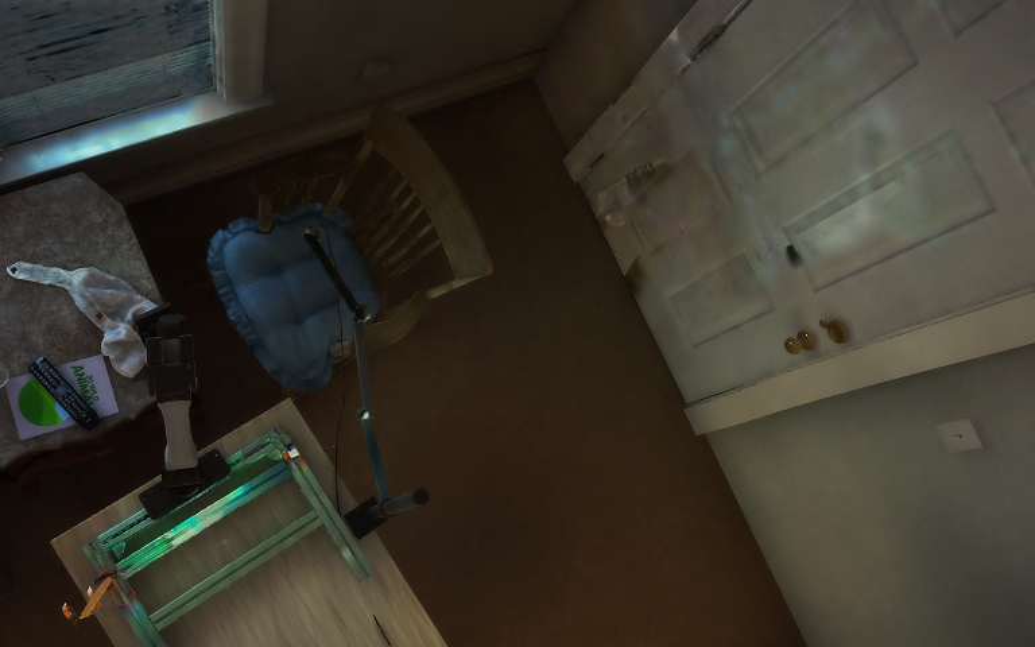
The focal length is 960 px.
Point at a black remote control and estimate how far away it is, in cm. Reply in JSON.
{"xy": [50, 375], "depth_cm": 233.2}
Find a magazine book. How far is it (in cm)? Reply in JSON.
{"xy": [28, 413], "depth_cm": 232.0}
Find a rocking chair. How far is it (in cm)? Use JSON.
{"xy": [415, 157], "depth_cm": 244.1}
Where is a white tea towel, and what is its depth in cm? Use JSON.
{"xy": [117, 306], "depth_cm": 241.8}
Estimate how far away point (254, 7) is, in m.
2.250
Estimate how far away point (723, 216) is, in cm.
284.1
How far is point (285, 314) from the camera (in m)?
2.650
